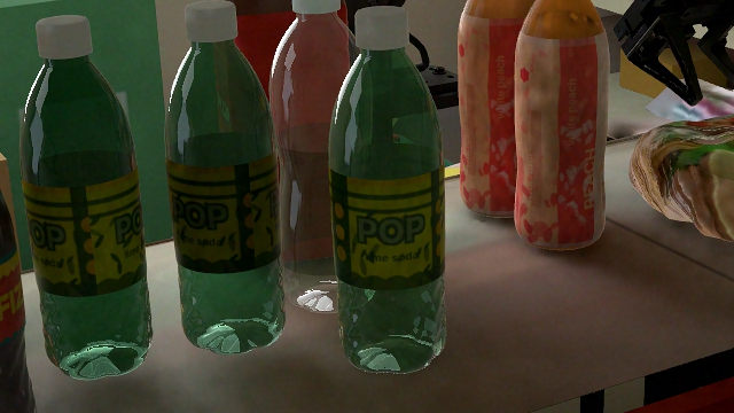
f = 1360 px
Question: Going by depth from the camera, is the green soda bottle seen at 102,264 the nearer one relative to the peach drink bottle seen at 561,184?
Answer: Yes

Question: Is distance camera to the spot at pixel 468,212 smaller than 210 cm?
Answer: Yes

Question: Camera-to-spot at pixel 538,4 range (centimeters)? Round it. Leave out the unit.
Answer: 92

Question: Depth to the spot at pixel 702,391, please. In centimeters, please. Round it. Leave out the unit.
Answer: 102

